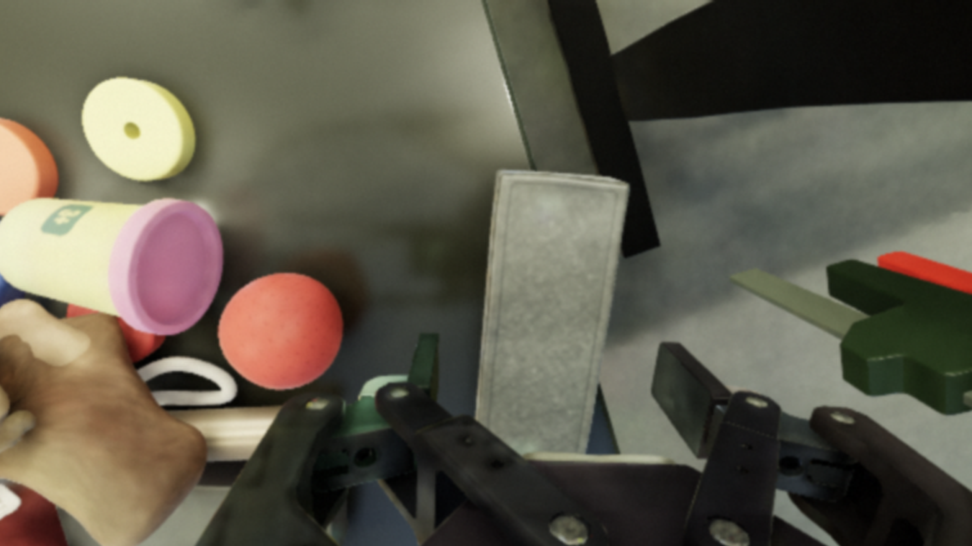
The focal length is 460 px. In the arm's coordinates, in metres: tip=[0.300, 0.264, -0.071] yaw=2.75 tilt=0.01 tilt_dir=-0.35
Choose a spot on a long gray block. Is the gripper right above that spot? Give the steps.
Long gray block: at (547, 236)
Spot straight below the gripper: (539, 337)
Offset right in the image: about -0.001 m
Offset up in the image: about 0.041 m
Image right, in the arm's axes = (cos(yaw), sin(yaw)) = (cos(2.75), sin(2.75)) = (-0.924, 0.382)
Image up, in the arm's axes = (-sin(yaw), cos(yaw)) = (-0.382, -0.924)
Move = offset right * image right + offset up * image up = -0.001 * (-0.924, 0.382) + 0.041 * (-0.382, -0.924) = (-0.015, -0.038) m
Target = tip + move = (0.300, 0.264) + (-0.015, -0.038) = (0.285, 0.226) m
Distance to move = sqrt((-0.015)^2 + (-0.038)^2) = 0.041 m
Lined up (within 0.02 m)? 0.041 >= 0.02, so no
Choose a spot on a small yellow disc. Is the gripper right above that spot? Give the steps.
Small yellow disc: at (146, 121)
Spot straight below the gripper: (539, 337)
Offset right in the image: about -0.153 m
Offset up in the image: about 0.075 m
Image right, in the arm's axes = (cos(yaw), sin(yaw)) = (cos(2.75), sin(2.75)) = (-0.924, 0.382)
Image up, in the arm's axes = (-sin(yaw), cos(yaw)) = (-0.382, -0.924)
Move = offset right * image right + offset up * image up = -0.153 * (-0.924, 0.382) + 0.075 * (-0.382, -0.924) = (0.113, -0.128) m
Target = tip + move = (0.300, 0.264) + (0.113, -0.128) = (0.413, 0.136) m
Distance to move = sqrt(0.113^2 + (-0.128)^2) = 0.171 m
Lined up (within 0.02 m)? 0.171 >= 0.02, so no
